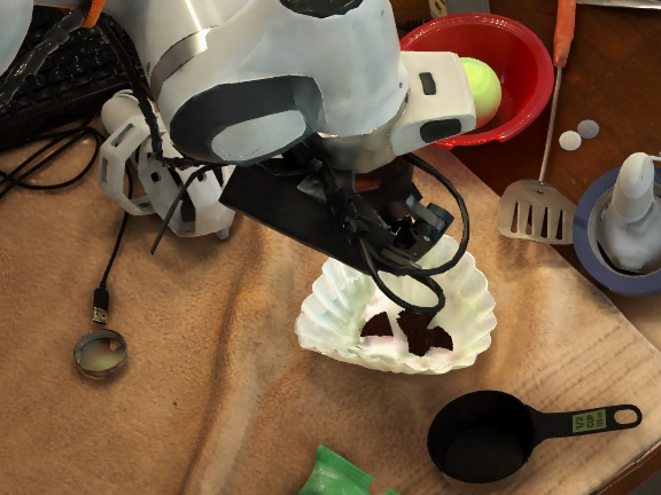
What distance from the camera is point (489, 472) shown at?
207.2 cm

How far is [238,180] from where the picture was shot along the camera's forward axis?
6.303 ft

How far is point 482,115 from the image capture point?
2.236 m

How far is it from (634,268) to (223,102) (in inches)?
18.90

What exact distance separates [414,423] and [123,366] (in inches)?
10.07

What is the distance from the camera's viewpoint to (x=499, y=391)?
206.7cm

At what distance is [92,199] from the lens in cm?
228.6

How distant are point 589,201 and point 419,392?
0.211 meters

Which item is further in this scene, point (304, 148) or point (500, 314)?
point (500, 314)

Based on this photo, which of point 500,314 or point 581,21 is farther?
point 581,21

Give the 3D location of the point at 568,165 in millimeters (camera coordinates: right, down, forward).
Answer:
(205, -71, 2238)

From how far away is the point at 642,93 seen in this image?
7.447ft

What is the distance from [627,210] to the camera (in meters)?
2.098

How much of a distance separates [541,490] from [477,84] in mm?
375

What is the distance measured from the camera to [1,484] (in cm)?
213.3

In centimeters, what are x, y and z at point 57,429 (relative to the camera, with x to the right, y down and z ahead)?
(-22.5, 15.0, 215.7)

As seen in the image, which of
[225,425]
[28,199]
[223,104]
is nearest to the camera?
[223,104]
